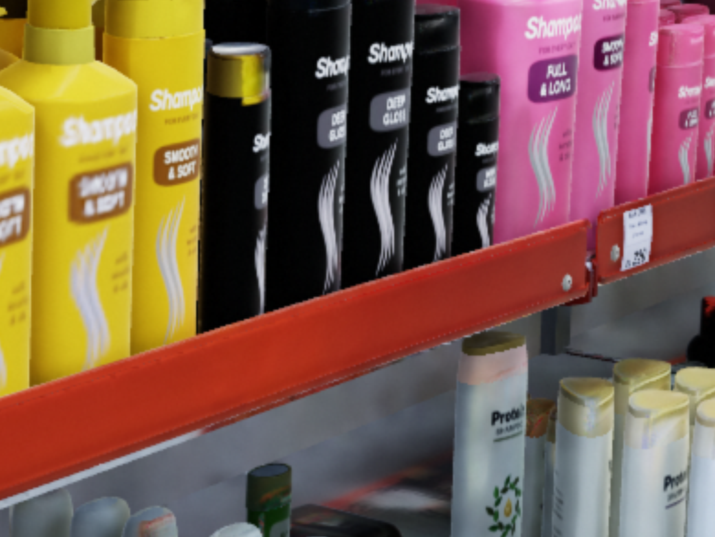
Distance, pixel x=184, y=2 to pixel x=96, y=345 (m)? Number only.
0.18

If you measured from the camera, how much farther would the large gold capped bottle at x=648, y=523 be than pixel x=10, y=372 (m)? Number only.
0.54

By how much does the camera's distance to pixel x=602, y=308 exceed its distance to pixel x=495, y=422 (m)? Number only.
0.95

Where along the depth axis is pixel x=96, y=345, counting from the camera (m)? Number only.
1.61

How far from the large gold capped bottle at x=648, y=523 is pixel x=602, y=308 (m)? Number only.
1.11

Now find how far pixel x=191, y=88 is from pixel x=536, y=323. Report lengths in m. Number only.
1.46

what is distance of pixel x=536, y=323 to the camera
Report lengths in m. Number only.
3.08

